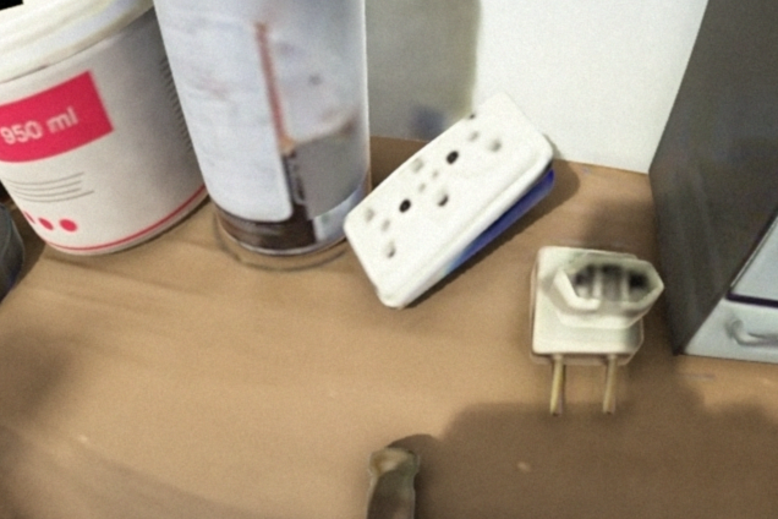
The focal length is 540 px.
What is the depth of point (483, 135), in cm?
18.1
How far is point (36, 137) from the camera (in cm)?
15.0
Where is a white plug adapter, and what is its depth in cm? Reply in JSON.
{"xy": [601, 287], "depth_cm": 15.5}
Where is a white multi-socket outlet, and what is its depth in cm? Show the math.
Position in the image: (401, 257)
Edge pixels: (362, 267), (539, 131)
Size in the image = sqrt((539 - 362)^2 + (267 - 131)^2) = 223 px
True size ≈ 7.4 cm
Distance from the camera = focal length * true size / size in the image = 540 * 7.4 / 223 = 17.9 cm
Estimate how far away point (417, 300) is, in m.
0.192
